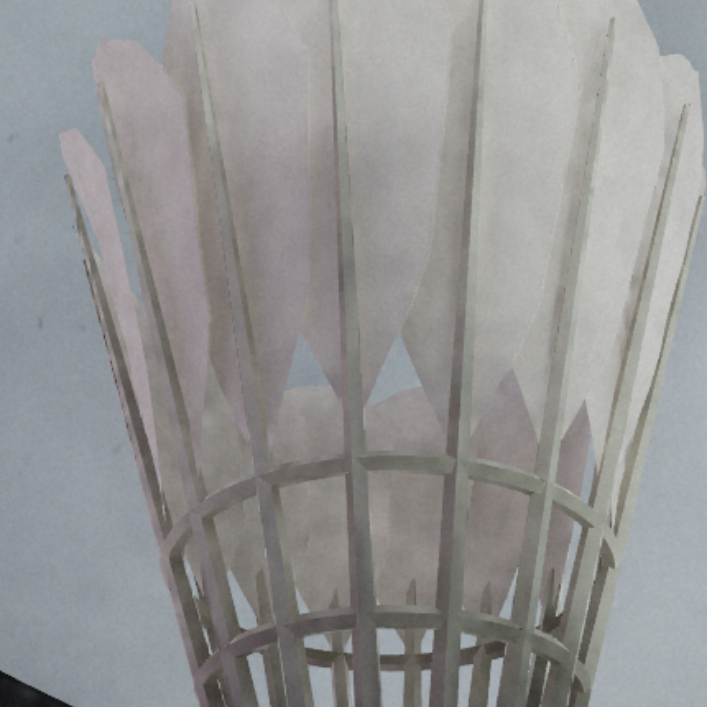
Estimate the distance from the camera to the surface at (191, 461). Answer in centimetres.
Answer:
8.1
For the log: distance between the surface at (354, 360) and the surface at (96, 181)? Answer in centimetres.
Answer:
3.5
Camera distance of the surface at (482, 229)? Answer in centimetres.
Answer:
8.1
How long would a straight line from the surface at (191, 461) to the surface at (482, 229) be? Answer in centimetres.
Answer:
2.7
Compute the depth of the surface at (660, 582) in camera coordinates. Answer in centimetres.
Answer:
18.8
how far is it the surface at (660, 582) to the surface at (480, 693)
Answer in centimetres.
Answer:
10.2
